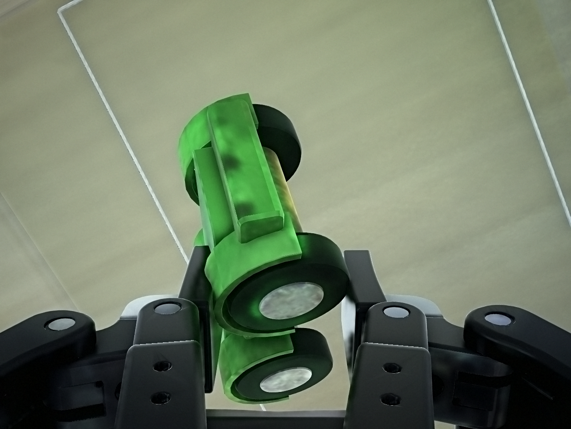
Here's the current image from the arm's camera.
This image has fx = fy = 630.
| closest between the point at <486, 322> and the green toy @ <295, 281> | The point at <486, 322> |
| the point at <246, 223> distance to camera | 12.9 centimeters |
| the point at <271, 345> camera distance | 16.8 centimeters |
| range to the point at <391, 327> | 11.6 centimeters |
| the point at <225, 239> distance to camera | 13.8 centimeters |
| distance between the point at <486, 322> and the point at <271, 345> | 6.8 centimeters |
